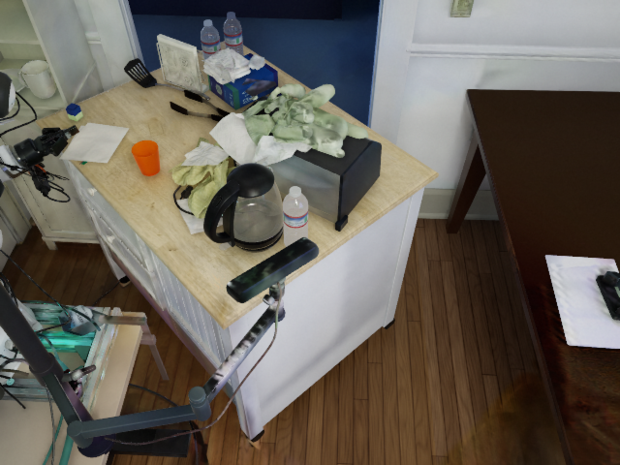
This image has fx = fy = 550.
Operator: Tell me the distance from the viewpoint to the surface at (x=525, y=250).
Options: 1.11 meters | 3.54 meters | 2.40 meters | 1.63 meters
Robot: 1.63 meters
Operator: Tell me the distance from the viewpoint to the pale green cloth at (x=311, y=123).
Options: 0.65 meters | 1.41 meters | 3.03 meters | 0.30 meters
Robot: 1.41 meters
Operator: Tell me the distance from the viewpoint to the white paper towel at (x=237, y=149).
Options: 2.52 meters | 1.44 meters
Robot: 1.44 meters
